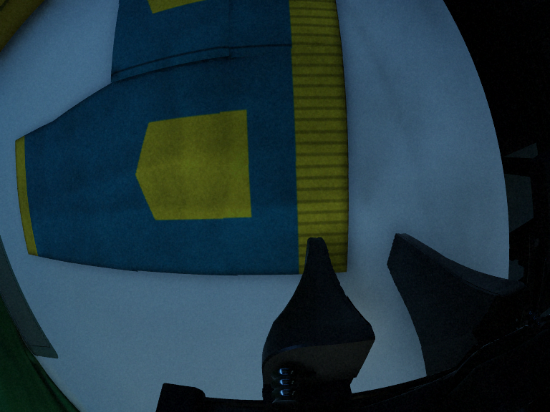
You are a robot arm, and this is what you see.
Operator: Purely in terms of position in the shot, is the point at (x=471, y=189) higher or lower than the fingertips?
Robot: Higher.
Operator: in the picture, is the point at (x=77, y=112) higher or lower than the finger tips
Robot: Higher.
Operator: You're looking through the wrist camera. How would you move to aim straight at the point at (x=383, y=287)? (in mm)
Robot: 37 millimeters to the right, 51 millimeters down.
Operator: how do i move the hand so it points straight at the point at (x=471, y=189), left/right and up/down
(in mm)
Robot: 103 millimeters to the right, 20 millimeters up.
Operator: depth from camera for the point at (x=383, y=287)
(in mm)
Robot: ~165 millimeters.
